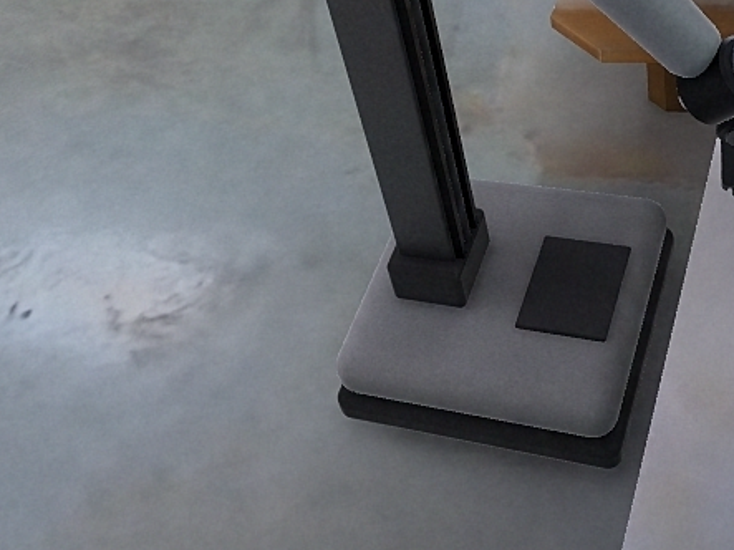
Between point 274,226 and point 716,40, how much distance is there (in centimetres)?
158.6

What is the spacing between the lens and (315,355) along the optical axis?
89.94 inches

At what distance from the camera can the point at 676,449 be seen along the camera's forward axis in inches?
44.44

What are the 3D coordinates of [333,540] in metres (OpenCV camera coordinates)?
(-0.054, 0.433, 2.032)

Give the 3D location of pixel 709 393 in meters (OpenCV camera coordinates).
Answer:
(0.324, 0.111, 1.159)

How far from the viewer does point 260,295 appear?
240.7 cm

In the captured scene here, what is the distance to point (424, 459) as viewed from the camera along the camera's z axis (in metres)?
2.094

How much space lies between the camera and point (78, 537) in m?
2.138

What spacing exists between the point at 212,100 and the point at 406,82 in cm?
120.4

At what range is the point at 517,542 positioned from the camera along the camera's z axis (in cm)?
196.2

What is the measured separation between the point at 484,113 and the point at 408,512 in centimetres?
95.2

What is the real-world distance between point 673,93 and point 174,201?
1073mm

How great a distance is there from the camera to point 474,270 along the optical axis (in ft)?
6.753

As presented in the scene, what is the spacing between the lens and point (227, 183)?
263.4 centimetres

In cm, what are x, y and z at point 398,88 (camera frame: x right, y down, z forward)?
(4.5, -26.5, 172.0)

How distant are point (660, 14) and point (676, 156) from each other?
146.8 cm

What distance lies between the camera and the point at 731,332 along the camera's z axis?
1.197 metres
